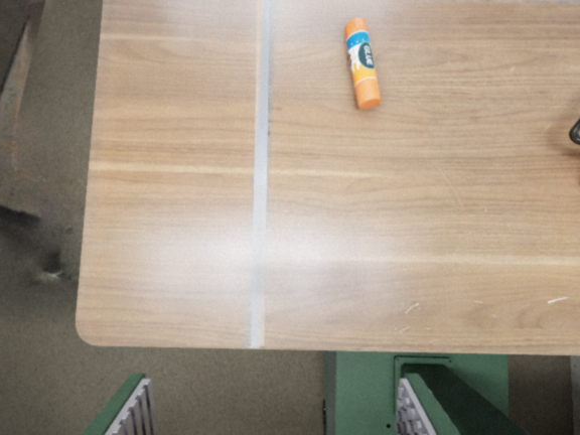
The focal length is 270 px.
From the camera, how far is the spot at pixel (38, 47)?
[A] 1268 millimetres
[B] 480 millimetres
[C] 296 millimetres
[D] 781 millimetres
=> [A]
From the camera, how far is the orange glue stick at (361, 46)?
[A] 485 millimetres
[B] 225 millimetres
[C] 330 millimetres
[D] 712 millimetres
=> [C]
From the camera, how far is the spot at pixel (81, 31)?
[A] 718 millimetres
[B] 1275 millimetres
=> [B]
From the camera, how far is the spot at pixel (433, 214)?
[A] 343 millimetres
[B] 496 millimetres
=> [A]
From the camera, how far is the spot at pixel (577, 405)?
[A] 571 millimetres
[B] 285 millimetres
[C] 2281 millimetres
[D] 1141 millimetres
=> [D]
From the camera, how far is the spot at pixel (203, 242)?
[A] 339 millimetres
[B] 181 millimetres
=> [A]
